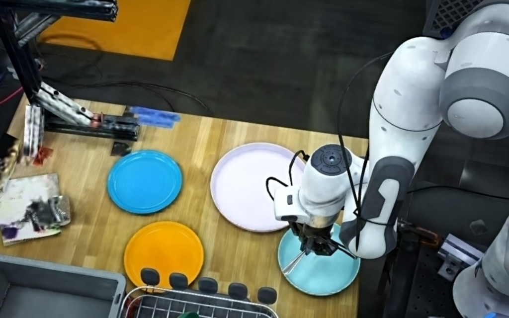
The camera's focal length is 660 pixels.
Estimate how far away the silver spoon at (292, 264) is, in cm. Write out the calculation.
Real size ≈ 6.7 cm
Opposite edges: (283, 274), (305, 252)
Apparent size = √((305 − 283)² + (274 − 252)²) = 31 px
Distance = focal length × real size ÷ apparent size = 660 × 6.7 ÷ 31 = 142.6 cm
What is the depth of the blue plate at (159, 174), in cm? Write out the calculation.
Real size ≈ 17.8 cm
Opposite edges: (107, 181), (181, 181)
Apparent size = 181 − 107 = 74 px
Distance = focal length × real size ÷ apparent size = 660 × 17.8 ÷ 74 = 158.8 cm
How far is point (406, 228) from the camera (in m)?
1.448
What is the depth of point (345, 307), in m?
1.441
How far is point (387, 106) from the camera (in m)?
0.951
